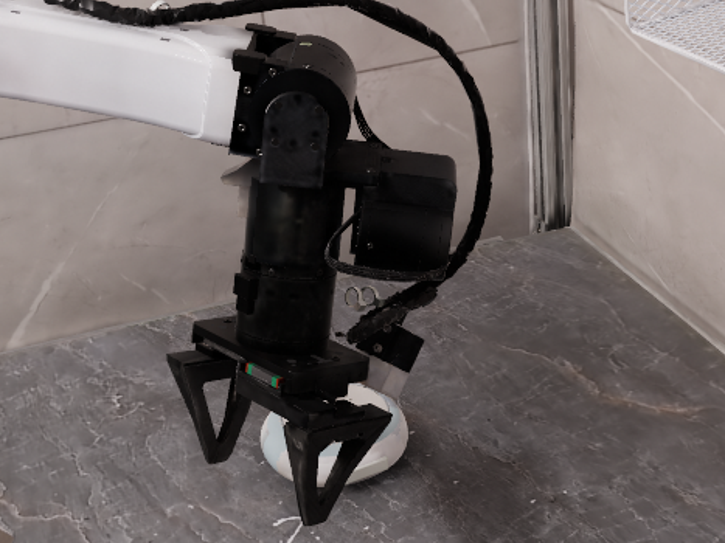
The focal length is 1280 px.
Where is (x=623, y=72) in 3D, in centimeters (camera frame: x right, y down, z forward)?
(24.1, -18.5, 119.9)

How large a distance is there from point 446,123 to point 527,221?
156mm

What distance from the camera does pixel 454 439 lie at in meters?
0.980

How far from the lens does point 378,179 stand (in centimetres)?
73.2

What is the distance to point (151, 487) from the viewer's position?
0.955 metres

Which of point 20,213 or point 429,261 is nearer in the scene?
point 429,261

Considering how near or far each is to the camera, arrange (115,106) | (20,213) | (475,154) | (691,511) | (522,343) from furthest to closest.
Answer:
(475,154) > (20,213) > (522,343) > (691,511) > (115,106)

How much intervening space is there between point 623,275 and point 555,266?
0.214 feet

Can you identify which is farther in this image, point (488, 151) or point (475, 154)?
point (475, 154)

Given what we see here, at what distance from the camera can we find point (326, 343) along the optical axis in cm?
78.4

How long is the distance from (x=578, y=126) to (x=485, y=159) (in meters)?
0.509

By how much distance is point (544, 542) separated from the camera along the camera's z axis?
865mm

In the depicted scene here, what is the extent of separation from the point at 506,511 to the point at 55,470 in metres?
0.350

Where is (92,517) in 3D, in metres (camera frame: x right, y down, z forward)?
(-0.197, 0.180, 0.928)

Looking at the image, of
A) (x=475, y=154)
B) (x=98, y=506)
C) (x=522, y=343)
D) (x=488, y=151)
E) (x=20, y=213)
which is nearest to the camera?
(x=488, y=151)

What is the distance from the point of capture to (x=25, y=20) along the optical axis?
0.701 m

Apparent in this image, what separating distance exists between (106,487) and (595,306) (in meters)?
0.460

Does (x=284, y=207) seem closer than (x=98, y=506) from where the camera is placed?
Yes

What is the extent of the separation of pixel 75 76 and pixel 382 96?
0.594 meters

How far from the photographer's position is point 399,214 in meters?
0.744

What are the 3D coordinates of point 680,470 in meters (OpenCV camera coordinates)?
(0.224, 0.140, 0.923)

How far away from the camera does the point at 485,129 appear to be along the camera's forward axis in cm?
82.2

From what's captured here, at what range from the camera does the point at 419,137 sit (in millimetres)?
1305
